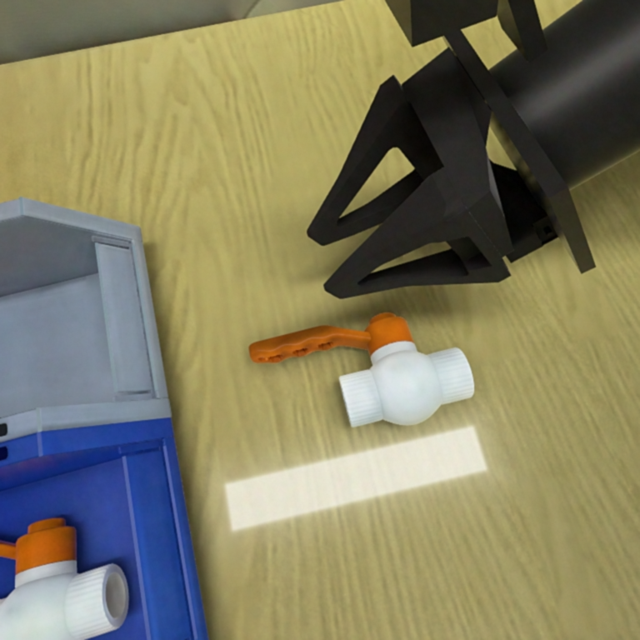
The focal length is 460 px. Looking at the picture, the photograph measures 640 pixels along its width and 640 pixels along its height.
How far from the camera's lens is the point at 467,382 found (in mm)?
246

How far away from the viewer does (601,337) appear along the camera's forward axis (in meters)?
0.287

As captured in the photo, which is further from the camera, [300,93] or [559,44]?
[300,93]

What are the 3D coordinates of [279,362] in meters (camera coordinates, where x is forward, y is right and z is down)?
(0.287, -0.025, 0.027)

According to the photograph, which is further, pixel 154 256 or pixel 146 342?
pixel 154 256

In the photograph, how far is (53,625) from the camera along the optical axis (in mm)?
211

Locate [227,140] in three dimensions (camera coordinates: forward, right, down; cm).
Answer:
(33.6, -6.9, -13.2)

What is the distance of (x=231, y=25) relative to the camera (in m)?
0.369

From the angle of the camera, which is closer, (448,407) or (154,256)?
(448,407)

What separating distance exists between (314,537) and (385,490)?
4.8 cm

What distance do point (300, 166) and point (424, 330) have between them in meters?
0.147

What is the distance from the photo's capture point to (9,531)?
0.847ft

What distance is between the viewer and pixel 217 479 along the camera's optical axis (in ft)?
0.876

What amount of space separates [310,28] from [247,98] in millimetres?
83

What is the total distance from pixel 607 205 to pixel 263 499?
299mm

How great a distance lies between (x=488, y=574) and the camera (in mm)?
250

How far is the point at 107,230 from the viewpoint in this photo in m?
0.268
